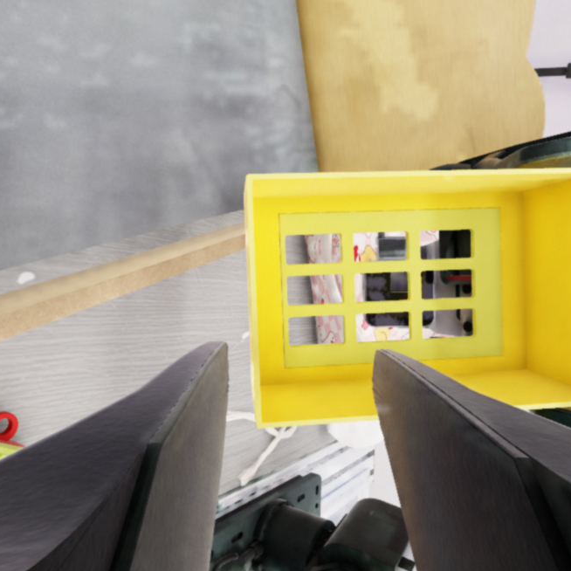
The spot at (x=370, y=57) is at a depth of 36.9 centimeters.
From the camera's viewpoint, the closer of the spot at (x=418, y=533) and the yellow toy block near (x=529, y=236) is the spot at (x=418, y=533).
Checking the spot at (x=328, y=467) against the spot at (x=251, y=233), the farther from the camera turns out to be the spot at (x=328, y=467).
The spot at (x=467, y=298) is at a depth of 15.3 centimeters.
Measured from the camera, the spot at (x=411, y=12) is 34.3 centimeters away.
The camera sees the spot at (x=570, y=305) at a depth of 13.5 centimeters.
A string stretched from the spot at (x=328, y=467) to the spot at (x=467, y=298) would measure 52.2 centimeters.
